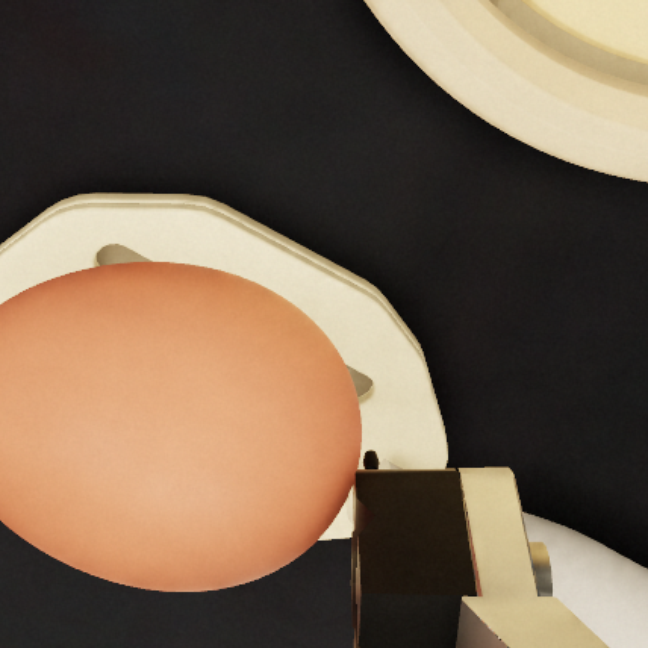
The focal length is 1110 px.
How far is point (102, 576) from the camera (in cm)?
9.9
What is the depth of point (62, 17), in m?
0.158
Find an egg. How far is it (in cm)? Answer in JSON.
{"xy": [200, 370], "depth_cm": 9.1}
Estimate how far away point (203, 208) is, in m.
0.171
